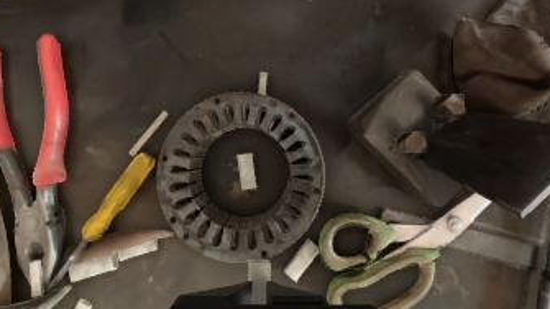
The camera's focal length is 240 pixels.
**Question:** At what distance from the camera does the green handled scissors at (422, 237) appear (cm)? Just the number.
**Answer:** 20

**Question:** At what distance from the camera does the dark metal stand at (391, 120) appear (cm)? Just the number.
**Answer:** 20

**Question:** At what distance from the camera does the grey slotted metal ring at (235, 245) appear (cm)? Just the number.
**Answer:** 19

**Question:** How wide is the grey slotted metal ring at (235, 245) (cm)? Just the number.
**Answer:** 13

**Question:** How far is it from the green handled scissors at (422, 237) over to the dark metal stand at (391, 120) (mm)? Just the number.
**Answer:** 100

